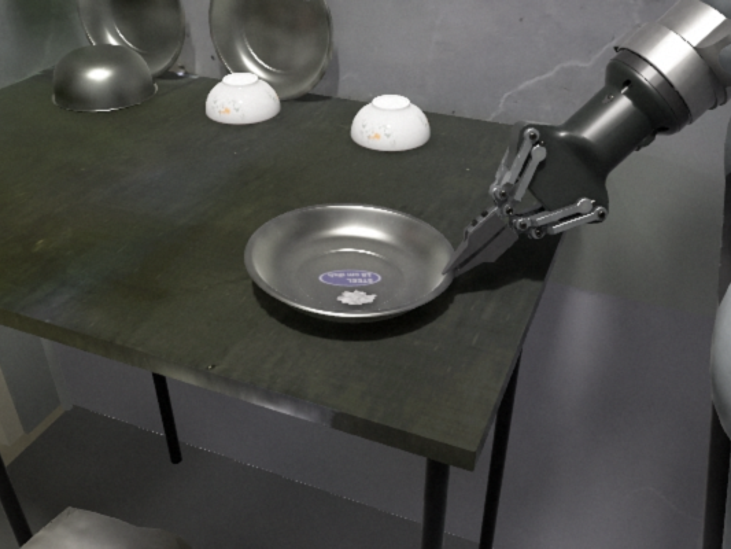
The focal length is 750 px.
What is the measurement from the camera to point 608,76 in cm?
52.6

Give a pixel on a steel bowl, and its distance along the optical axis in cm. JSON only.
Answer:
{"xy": [91, 72], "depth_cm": 86.5}

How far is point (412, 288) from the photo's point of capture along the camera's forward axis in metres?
0.574

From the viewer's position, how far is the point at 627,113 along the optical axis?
0.509 m

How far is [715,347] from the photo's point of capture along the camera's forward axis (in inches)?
11.70

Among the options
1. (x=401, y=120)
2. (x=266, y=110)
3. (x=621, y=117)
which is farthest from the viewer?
(x=266, y=110)

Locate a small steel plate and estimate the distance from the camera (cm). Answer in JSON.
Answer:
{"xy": [318, 276], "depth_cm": 58.4}

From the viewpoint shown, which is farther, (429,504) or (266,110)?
(266,110)

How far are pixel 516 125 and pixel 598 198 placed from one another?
3.11 inches

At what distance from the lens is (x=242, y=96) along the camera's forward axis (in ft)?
2.762

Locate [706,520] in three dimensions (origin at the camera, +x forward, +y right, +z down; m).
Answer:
(0.406, 0.186, 0.134)

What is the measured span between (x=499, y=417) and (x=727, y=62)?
0.646 meters

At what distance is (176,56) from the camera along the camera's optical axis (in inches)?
36.91

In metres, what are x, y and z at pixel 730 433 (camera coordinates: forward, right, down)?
(0.305, 0.149, 0.065)

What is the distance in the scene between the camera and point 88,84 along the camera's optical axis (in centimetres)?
86.5

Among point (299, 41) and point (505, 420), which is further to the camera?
point (505, 420)

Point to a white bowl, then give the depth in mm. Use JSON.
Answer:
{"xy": [244, 91], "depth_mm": 845}

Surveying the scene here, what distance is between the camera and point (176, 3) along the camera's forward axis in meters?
0.938

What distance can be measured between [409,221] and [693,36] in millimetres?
248
